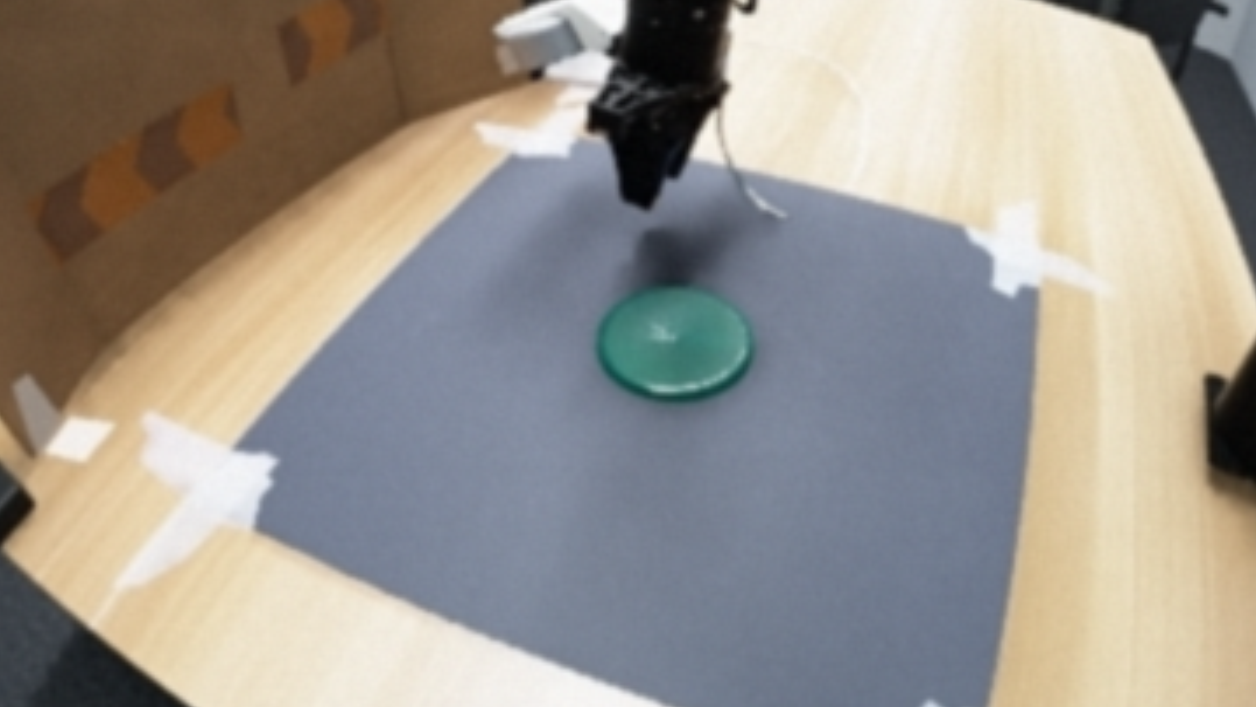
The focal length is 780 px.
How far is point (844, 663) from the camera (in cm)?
30.9
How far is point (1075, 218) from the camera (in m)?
0.524
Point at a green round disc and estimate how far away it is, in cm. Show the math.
Location: (659, 358)
Edge pixels: (595, 344), (751, 344)
Apparent size = 751 − 595 = 156 px
Actual size ≈ 8.6 cm
Distance = focal length × actual size ÷ apparent size = 780 × 8.6 ÷ 156 = 43.0 cm
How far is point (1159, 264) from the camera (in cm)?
49.0
